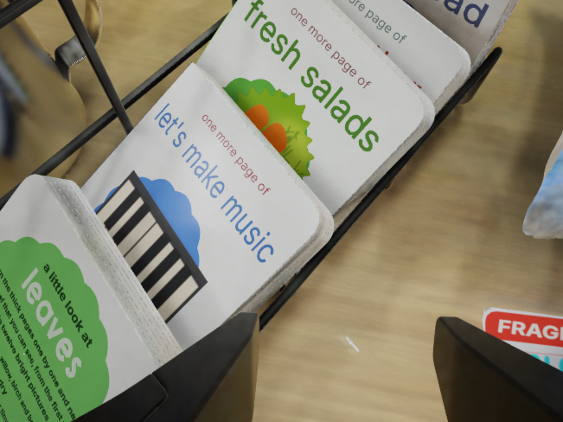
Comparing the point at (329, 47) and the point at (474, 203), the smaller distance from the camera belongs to the point at (329, 47).
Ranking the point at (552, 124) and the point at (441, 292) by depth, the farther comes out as the point at (552, 124).
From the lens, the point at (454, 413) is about 3.7 inches away.
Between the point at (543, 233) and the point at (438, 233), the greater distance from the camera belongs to the point at (438, 233).
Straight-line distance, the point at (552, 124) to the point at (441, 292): 4.4 inches.
